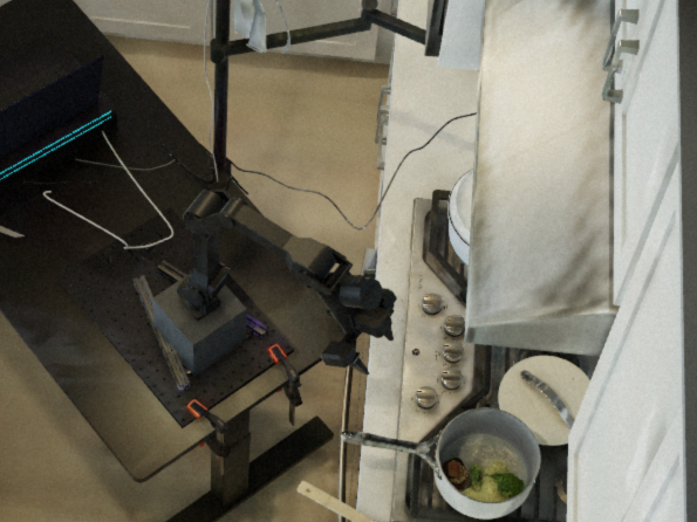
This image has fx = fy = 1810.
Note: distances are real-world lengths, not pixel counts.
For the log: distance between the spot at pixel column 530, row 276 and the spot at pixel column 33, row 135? 1.56 meters
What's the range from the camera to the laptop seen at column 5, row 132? 3.90 meters
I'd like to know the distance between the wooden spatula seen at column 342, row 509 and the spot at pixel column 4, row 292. 0.94 meters
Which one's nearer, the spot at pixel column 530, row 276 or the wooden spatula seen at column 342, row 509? The spot at pixel column 530, row 276
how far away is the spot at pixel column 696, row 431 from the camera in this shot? 2.00 meters
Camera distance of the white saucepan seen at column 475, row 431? 3.59 meters
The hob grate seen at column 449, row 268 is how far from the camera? 3.80 meters
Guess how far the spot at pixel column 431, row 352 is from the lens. 3.73 meters
